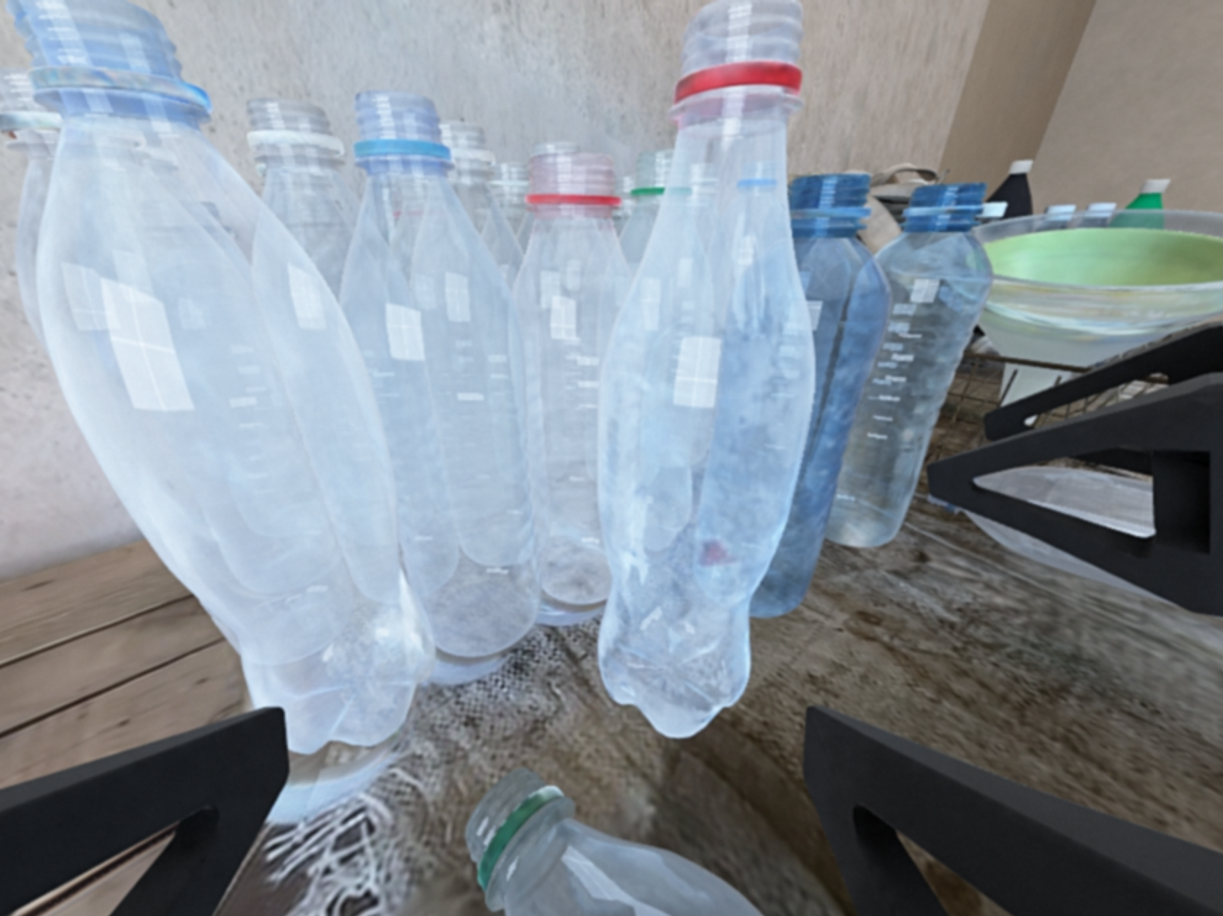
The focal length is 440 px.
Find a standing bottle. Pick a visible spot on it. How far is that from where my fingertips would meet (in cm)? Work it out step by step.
Where the fingertips would meet: pixel (546, 740), depth ≈ 7.8 cm
Standing bottle: pixel (421, 260), depth ≈ 13.5 cm
Forward = object depth - fingertip depth = 13.5 - 7.8 = 5.7 cm
Right of the fingertips ≈ -4.4 cm
Down from the fingertips ≈ -11.2 cm
Total distance = √(forward² + right² + down²) = √(5.7² + (-4.4)² + (-11.2)²) = 13.3 cm
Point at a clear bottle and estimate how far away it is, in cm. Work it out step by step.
Position in the image: (691, 550)
Edge pixels: (706, 4), (706, 724)
Span in the image = 724 - 4 = 720 px
Real span ≈ 20.6 cm
Depth = focal length · real span / span in the image = 440 · 20.6 / 720 = 12.6 cm
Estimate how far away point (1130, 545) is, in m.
0.14
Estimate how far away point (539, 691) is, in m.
0.20
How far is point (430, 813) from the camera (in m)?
0.16
